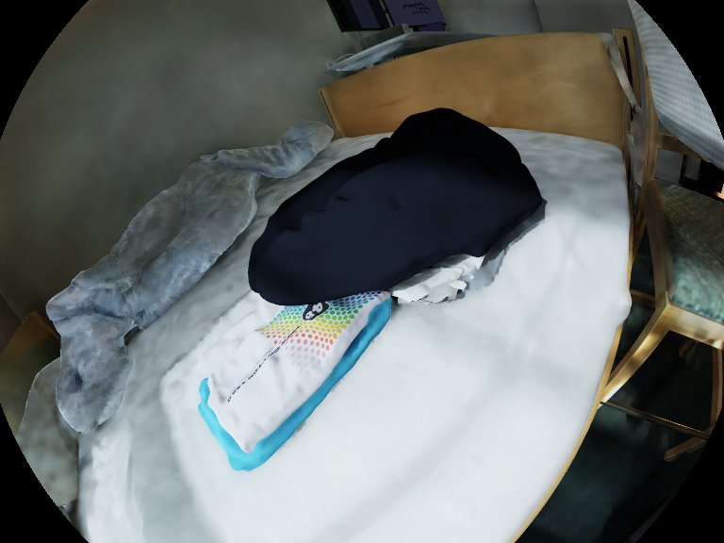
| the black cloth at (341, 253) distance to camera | 336 mm. |
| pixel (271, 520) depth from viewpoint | 180 mm. |
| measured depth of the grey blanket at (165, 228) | 704 mm. |
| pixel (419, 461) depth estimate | 198 mm. |
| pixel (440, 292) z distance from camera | 311 mm. |
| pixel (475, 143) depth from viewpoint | 382 mm. |
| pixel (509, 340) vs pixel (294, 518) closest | Pixel (294, 518). |
